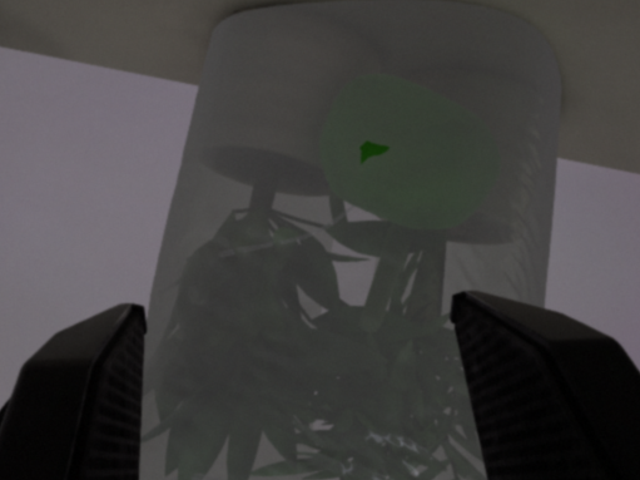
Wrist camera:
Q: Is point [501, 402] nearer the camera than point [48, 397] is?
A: No.
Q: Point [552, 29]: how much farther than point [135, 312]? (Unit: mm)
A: 318 mm.
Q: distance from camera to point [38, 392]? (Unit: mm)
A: 69 mm.
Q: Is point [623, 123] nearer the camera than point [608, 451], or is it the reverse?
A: Point [608, 451].
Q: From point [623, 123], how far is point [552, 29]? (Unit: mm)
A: 121 mm.
